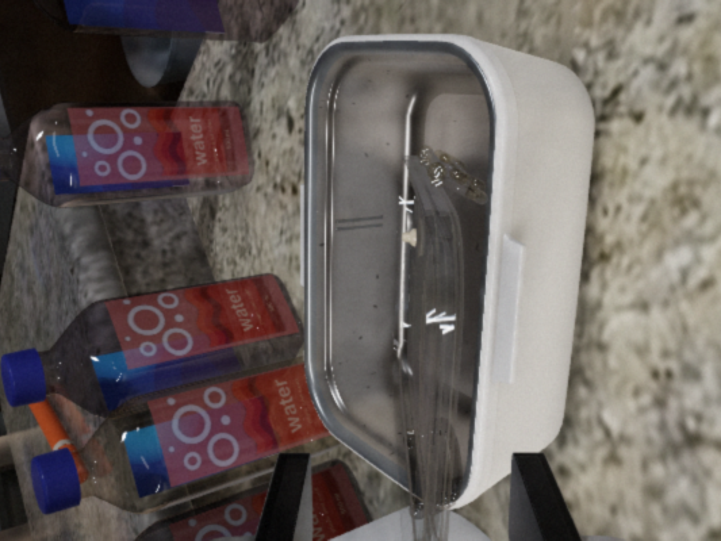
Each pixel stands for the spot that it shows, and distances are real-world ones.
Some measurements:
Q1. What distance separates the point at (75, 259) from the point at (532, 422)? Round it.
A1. The distance is about 36 centimetres.

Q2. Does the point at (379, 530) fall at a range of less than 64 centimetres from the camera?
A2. yes

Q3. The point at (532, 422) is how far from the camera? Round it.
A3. The point at (532, 422) sits about 29 centimetres away.

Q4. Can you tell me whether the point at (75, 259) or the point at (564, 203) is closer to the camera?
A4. The point at (564, 203) sits closer.

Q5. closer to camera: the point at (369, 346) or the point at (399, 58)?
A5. The point at (399, 58), by the look of it.

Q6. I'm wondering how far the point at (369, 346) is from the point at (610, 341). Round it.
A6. Somewhere around 13 centimetres.

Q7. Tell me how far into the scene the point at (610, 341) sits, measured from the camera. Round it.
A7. The point at (610, 341) sits about 29 centimetres away.

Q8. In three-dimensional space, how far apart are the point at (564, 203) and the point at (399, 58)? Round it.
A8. Just about 9 centimetres.

